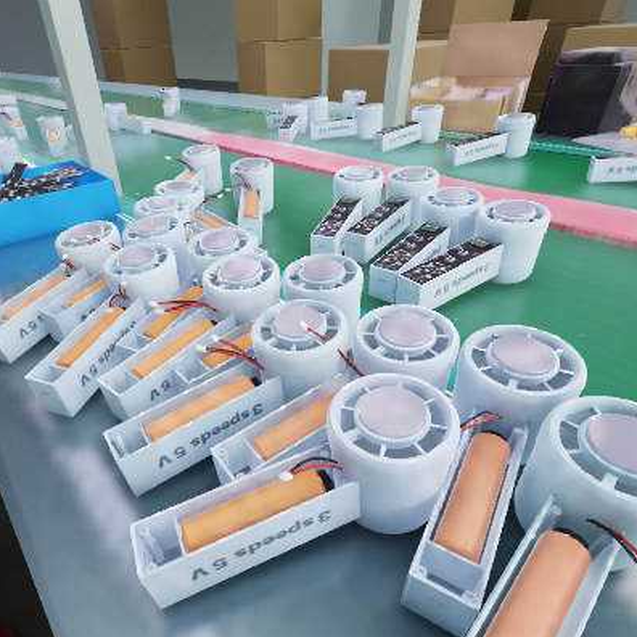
From the camera, the spot at pixel (97, 446) is more distant than the spot at pixel (632, 451) by 6.3 centimetres.
From the camera, the spot at pixel (229, 160) is more distant than the spot at pixel (230, 512) by 70.6 centimetres.
From the camera, the spot at pixel (55, 369) is more distant than the spot at pixel (446, 624) by 9.4 centimetres.
Measured from the camera, the spot at pixel (78, 605) is 17.2 centimetres away.
Going straight from the spot at pixel (632, 451) to the spot at pixel (55, 369) covers 31.2 centimetres.
